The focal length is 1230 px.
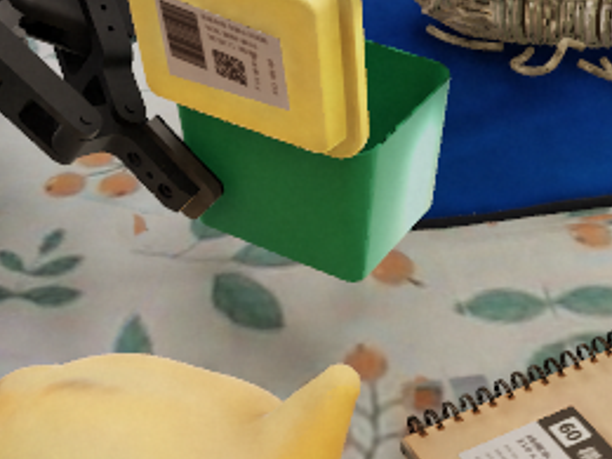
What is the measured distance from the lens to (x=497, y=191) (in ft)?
2.006

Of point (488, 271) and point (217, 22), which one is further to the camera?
point (488, 271)

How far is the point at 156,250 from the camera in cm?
58.6

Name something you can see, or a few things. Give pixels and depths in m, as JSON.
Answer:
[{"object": "box", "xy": [302, 67], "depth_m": 0.373}]

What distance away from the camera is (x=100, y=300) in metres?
0.559

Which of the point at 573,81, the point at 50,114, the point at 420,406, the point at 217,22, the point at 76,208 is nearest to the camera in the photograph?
the point at 217,22

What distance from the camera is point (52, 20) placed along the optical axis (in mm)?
452

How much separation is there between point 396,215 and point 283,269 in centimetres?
12.9

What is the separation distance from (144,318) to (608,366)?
0.662 ft

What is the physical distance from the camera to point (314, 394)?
351 mm

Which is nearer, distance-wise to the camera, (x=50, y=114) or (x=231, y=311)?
(x=50, y=114)

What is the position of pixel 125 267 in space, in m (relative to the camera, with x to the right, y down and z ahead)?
(-0.083, 0.017, 0.577)

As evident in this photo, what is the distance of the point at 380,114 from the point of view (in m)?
0.480

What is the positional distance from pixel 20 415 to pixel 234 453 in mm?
65

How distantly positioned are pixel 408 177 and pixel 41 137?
133mm

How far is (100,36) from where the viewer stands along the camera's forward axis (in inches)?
17.60

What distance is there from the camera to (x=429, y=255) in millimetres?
577

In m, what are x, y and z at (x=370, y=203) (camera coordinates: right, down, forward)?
(0.023, -0.009, 0.426)
